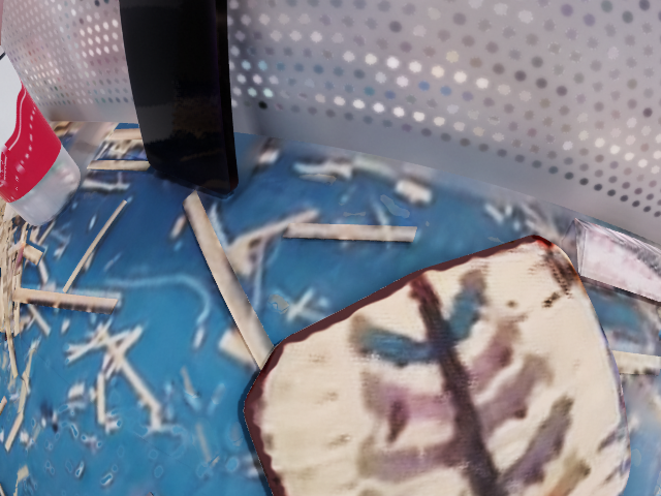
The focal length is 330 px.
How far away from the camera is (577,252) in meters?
0.15

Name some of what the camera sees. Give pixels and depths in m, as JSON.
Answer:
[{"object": "black phone", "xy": [159, 40], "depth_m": 0.128}]

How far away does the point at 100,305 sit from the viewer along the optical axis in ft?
0.49

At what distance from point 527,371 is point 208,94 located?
0.19 metres

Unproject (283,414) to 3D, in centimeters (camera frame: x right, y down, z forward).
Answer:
(-1.8, 6.5, 11.7)

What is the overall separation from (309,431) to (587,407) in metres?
0.12

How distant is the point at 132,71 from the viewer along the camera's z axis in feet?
0.49

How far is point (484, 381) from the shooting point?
118 millimetres

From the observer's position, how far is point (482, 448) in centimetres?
10.4

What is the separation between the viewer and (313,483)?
4.03 inches

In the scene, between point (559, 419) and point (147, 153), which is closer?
point (559, 419)

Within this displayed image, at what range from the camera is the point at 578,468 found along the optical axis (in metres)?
0.09

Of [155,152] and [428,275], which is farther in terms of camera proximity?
[155,152]

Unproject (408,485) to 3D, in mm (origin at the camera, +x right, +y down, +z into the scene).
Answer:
(30, 90, 100)

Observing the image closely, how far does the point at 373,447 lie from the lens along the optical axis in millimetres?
109

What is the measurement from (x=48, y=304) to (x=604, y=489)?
0.32 m

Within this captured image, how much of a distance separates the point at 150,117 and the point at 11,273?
0.520 ft
